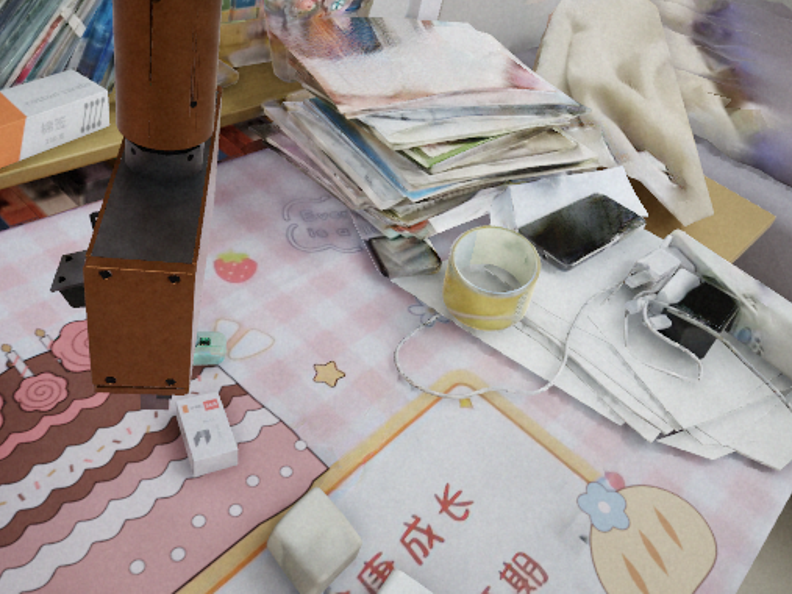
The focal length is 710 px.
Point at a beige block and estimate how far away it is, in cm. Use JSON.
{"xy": [314, 544], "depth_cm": 41.7}
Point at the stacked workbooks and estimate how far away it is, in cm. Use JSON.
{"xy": [367, 61], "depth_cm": 71.2}
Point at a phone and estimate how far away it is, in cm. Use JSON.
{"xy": [580, 232], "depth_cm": 73.0}
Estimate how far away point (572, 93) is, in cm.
106.8
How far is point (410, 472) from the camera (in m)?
0.498
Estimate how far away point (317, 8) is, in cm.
77.5
